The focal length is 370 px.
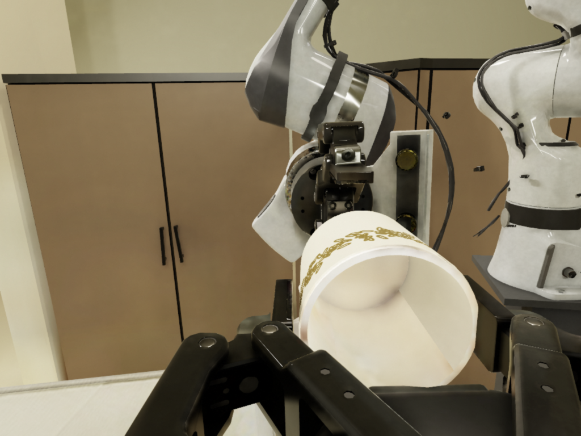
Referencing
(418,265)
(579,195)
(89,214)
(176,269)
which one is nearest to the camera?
(418,265)

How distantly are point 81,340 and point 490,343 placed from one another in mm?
1525

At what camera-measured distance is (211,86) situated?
1.212 m

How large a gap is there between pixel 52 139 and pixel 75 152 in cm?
7.3

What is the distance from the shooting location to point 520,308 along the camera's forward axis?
26.86 inches

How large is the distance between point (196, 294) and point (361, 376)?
1.302 m

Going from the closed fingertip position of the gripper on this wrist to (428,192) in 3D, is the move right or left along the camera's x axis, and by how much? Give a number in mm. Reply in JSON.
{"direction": "right", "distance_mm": 102}

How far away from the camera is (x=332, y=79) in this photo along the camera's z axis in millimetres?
404

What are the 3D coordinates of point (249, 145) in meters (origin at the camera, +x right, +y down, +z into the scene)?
(-0.140, -0.250, 1.282)

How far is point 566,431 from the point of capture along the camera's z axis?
0.226ft

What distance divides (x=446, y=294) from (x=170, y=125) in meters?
1.207

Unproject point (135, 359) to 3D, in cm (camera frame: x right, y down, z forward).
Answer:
(-58.5, 53.3, 140.1)

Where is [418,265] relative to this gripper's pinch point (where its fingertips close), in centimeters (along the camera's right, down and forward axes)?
(2.9, -0.9, 1.8)

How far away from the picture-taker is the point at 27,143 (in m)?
1.154

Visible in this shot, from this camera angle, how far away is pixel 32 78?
1.110 metres

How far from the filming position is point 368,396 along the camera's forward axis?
80 millimetres

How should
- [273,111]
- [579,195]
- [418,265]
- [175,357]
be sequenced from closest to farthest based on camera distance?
[175,357], [418,265], [273,111], [579,195]

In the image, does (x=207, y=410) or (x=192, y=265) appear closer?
(x=207, y=410)

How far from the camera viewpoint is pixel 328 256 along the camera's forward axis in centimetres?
14.3

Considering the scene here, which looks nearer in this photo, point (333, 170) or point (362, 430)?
point (362, 430)

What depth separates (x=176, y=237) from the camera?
1271mm

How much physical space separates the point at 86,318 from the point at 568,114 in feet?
4.851

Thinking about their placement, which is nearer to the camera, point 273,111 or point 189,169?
point 273,111

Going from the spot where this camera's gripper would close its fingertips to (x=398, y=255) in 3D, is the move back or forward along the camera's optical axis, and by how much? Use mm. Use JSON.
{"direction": "forward", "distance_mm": 31}

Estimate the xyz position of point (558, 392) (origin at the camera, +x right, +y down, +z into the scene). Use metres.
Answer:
(0.057, 0.037, 0.079)

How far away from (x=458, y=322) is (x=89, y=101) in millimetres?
1291

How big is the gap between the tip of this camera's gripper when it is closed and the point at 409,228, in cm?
22.4
